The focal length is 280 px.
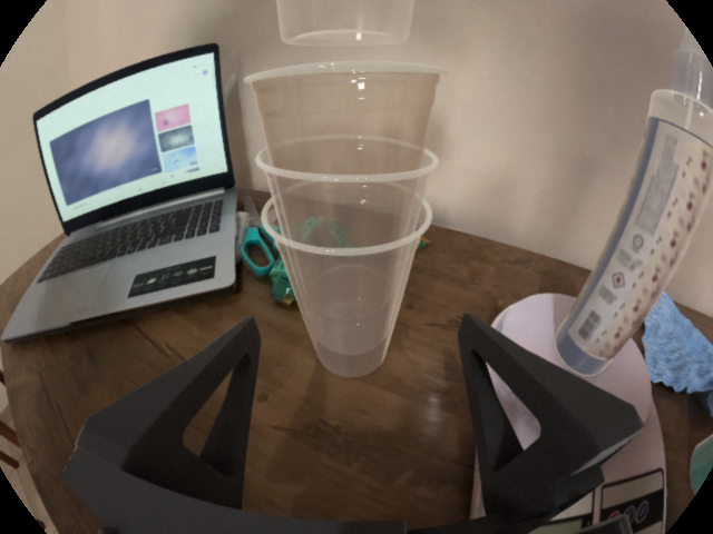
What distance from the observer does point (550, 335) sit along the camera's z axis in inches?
6.34

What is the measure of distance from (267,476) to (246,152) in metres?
0.46

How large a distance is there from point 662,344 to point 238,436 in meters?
0.37

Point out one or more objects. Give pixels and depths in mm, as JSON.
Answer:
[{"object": "silver laptop", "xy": [98, 161], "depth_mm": 294}, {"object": "spray bottle", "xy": [658, 180], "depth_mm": 69}, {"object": "clear plastic cup", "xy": [341, 285], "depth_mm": 115}, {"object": "teal scissors", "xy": [247, 241], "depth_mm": 294}]

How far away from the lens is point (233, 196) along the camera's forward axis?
0.39 metres

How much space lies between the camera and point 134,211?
0.36 meters

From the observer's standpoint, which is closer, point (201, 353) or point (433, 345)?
point (201, 353)

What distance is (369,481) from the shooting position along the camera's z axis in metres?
0.12

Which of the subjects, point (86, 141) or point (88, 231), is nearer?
point (86, 141)

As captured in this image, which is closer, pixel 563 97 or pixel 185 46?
pixel 563 97

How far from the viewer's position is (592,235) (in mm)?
268

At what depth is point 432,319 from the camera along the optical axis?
22.2 cm

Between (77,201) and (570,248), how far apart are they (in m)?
0.76

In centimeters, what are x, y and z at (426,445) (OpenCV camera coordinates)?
(4.1, 10.6, 14.1)

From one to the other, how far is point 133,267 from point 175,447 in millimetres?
293

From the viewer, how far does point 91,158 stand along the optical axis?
0.936 feet

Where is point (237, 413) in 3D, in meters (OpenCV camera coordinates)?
(-0.043, 0.053, 0.086)

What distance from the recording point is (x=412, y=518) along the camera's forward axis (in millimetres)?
105
